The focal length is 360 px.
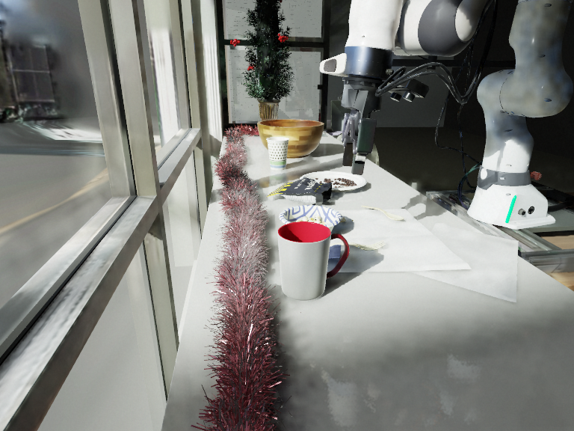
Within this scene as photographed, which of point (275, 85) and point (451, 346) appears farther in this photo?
point (275, 85)

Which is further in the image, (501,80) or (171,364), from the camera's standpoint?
(171,364)

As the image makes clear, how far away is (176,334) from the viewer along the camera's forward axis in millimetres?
1102

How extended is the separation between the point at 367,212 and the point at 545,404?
61.4cm

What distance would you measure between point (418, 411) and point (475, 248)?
474mm

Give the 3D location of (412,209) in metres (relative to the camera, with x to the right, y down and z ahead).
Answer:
(0.349, -0.015, 0.996)

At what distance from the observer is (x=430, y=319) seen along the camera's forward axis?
0.545 meters

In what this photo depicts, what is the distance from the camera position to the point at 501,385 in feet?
1.395

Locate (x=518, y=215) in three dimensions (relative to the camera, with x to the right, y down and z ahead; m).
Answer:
(0.615, 0.001, 0.941)

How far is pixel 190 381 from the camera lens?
0.439 m

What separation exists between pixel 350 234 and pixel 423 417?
1.570 ft

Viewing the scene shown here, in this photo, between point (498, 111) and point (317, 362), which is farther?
point (498, 111)

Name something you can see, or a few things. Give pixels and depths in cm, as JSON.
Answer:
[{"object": "white mug", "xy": [303, 269], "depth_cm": 56.3}, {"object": "white sheet", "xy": [486, 251], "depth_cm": 75.3}, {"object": "white patterned paper cup", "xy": [278, 152], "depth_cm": 137.6}, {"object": "small fir", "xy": [272, 58], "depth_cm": 189.2}]

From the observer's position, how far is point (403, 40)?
640 mm

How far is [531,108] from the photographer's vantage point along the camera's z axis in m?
0.810

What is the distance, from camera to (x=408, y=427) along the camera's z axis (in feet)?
1.235

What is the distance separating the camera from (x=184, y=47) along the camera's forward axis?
1.913m

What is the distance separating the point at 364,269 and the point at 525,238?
0.486 metres
